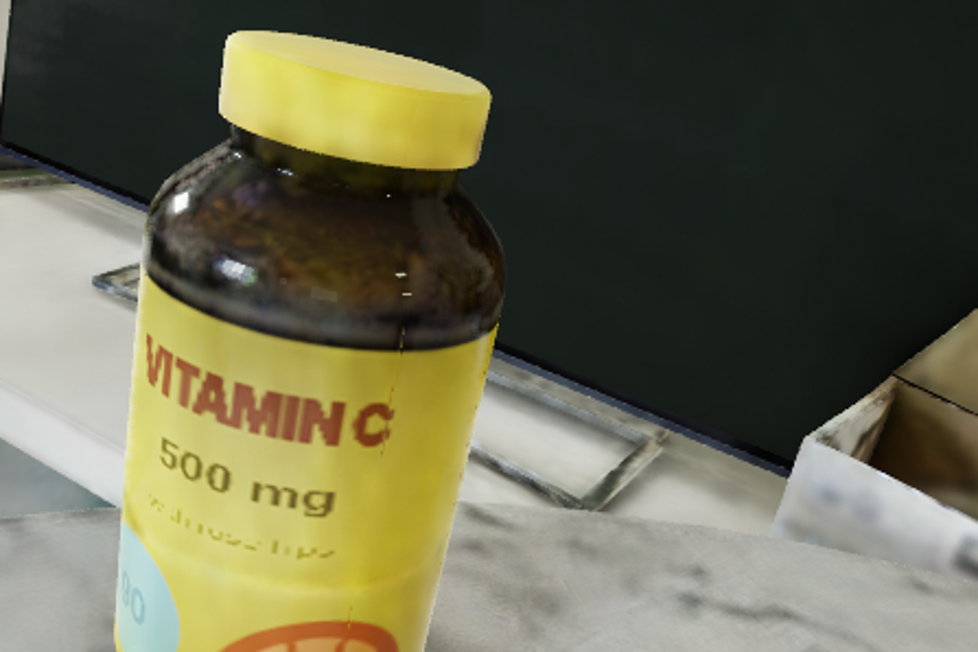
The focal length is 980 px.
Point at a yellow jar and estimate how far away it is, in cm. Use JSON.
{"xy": [296, 429], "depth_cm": 19.6}
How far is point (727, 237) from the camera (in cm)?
65.9
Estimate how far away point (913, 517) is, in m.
0.48
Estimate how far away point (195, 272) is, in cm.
18.9
